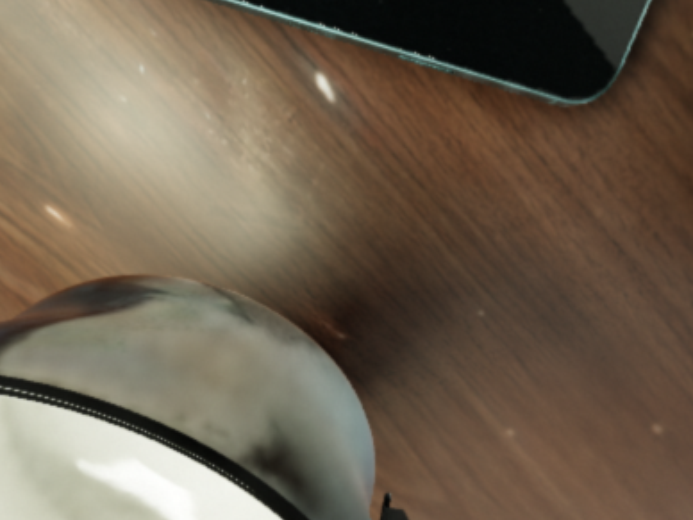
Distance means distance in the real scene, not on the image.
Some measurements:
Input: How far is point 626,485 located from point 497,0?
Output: 8.2 in
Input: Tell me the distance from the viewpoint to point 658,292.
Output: 5.5 in
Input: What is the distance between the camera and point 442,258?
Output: 5.8 in
